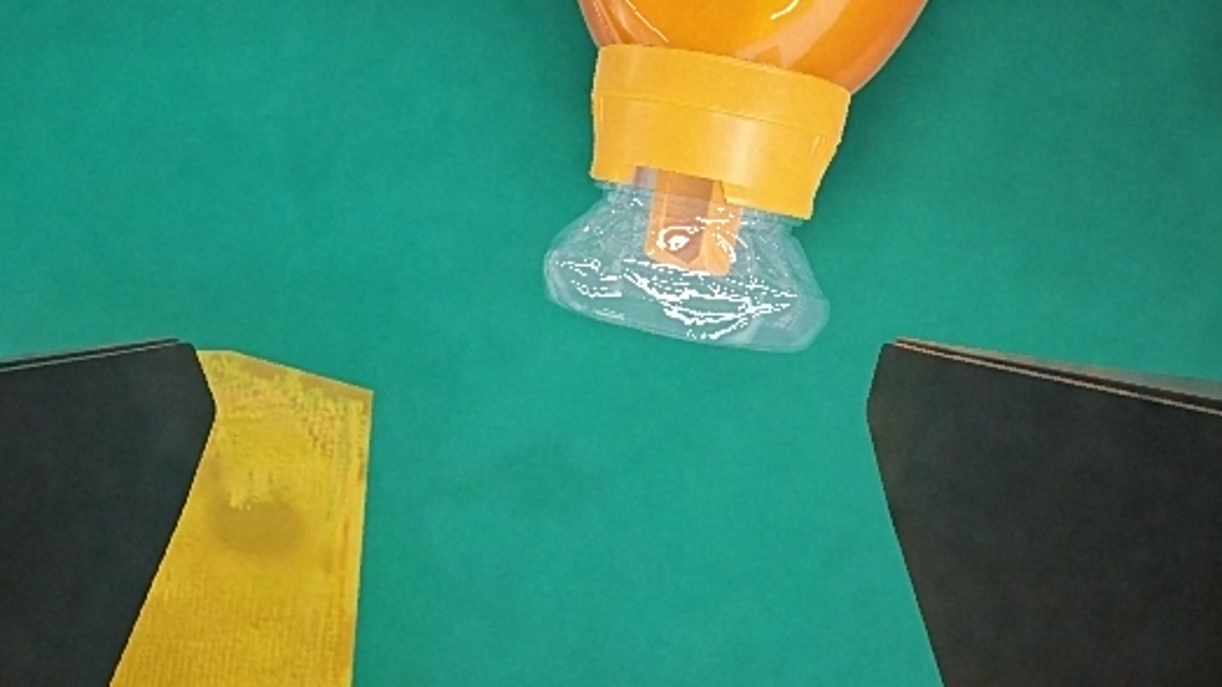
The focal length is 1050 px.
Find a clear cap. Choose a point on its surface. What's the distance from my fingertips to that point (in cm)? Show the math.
Where the fingertips would meet: at (538, 372), depth ≈ 11.7 cm
Clear cap: at (641, 272), depth ≈ 20.5 cm
Forward = object depth - fingertip depth = 20.5 - 11.7 = 8.8 cm
Right of the fingertips ≈ 1.5 cm
Down from the fingertips ≈ -1.3 cm
Distance = √(forward² + right² + down²) = √(8.8² + 1.5² + (-1.3)²) = 9.0 cm
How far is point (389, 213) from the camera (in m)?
0.302
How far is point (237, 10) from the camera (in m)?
0.320
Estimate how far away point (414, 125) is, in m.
0.299
